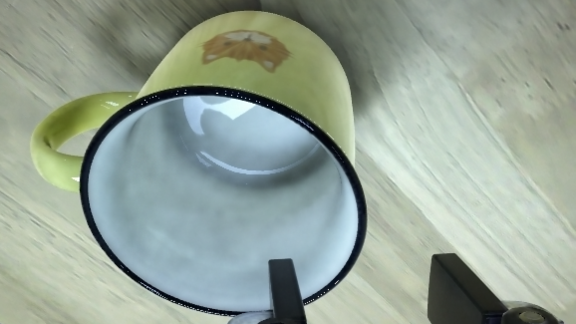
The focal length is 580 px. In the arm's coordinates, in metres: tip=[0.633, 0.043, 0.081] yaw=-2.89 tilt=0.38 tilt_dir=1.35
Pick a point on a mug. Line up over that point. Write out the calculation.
Mug: at (265, 110)
Going straight down, the gripper lands at: (360, 238)
Error right in the image ≈ -0.040 m
Error up in the image ≈ 0.004 m
Image right, in the arm's axes = (cos(yaw), sin(yaw)) = (cos(-2.89), sin(-2.89)) = (-0.969, -0.249)
Image up, in the arm's axes = (-sin(yaw), cos(yaw)) = (0.249, -0.969)
Move = error right * image right + error up * image up = -0.040 * (-0.969, -0.249) + 0.004 * (0.249, -0.969) = (0.040, 0.006) m
Goal = tip + move = (0.633, 0.043) + (0.040, 0.006) = (0.673, 0.049) m
Length of the move = sqrt(0.040^2 + 0.006^2) = 0.040 m
Lined up to begin with (within 0.02 m)? 0.040 >= 0.02, so no
